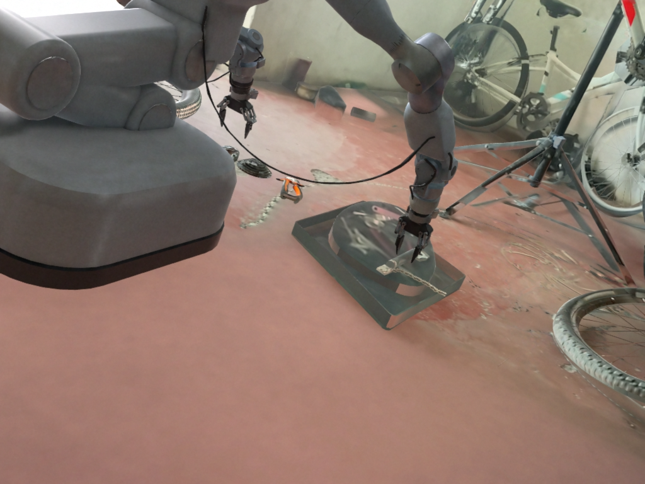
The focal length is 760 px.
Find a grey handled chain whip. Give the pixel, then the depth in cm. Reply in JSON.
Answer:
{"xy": [399, 261], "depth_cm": 201.1}

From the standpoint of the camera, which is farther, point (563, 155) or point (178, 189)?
point (563, 155)

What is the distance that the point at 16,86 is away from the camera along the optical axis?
1297 millimetres

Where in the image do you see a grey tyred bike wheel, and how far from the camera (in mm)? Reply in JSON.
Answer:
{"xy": [598, 368], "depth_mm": 1897}

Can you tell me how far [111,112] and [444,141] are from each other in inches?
28.60

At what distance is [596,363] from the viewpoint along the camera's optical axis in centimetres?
190.9

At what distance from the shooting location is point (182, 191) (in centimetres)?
152.9

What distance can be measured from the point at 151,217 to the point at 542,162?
1.944 meters

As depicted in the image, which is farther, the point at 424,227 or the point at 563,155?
the point at 563,155

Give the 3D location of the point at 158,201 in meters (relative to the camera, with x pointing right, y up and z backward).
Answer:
(-0.316, 0.078, -1.470)

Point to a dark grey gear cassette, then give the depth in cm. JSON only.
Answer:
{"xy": [259, 169], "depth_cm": 239.3}

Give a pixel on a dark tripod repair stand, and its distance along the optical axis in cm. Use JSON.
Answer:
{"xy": [591, 69], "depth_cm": 278.0}

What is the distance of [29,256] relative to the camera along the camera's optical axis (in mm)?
1350

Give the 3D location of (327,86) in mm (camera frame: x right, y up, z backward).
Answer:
(25, 719, -3535)

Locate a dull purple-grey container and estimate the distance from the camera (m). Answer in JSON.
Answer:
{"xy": [303, 64], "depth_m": 3.468}

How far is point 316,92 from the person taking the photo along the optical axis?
348.1 centimetres

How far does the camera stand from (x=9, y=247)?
1.349 meters

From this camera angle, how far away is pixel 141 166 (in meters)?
1.471

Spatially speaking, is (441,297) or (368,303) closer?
(368,303)

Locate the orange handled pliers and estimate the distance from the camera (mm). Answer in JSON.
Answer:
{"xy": [298, 198], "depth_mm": 2287}

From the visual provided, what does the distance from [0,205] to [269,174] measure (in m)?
1.170

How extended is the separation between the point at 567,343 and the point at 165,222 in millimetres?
1117

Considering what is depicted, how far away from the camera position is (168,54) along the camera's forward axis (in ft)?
5.234
